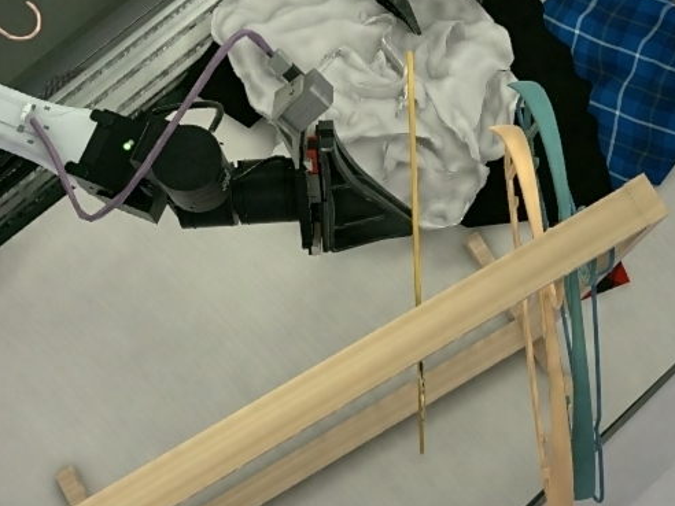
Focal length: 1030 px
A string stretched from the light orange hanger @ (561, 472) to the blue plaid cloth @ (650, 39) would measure 0.76 m.
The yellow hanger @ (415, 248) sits 0.84 m from the camera.
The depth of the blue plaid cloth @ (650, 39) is 1.39 m.
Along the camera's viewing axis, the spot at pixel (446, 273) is 1.36 m out.
